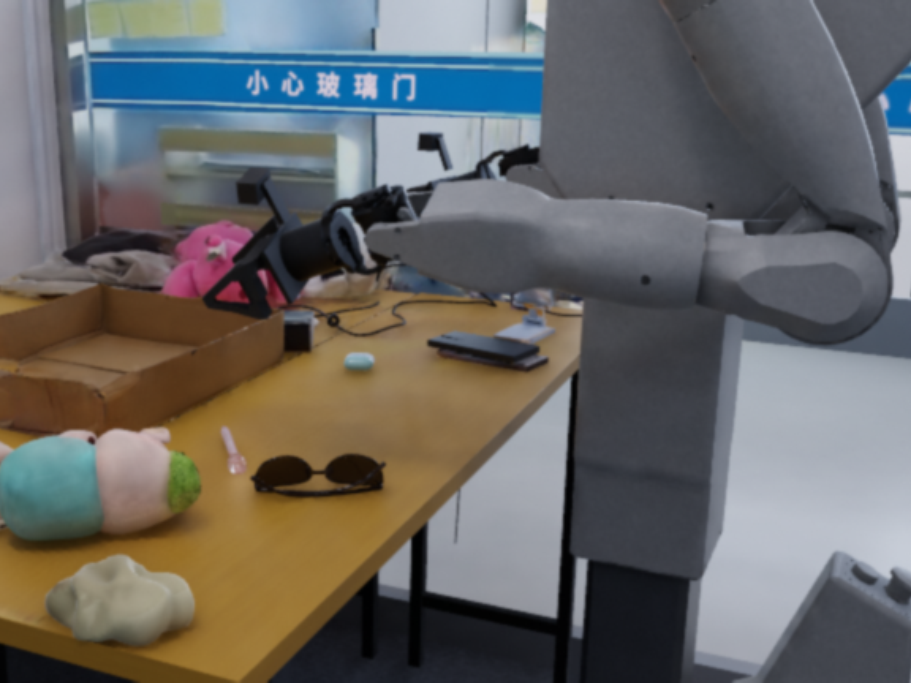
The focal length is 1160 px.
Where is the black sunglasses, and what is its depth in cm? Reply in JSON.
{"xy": [361, 467], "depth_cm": 127.1}
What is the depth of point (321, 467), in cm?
134.8
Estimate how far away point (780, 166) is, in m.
1.067
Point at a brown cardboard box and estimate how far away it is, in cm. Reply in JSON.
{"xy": [113, 350], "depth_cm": 181.5}
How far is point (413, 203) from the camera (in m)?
1.239
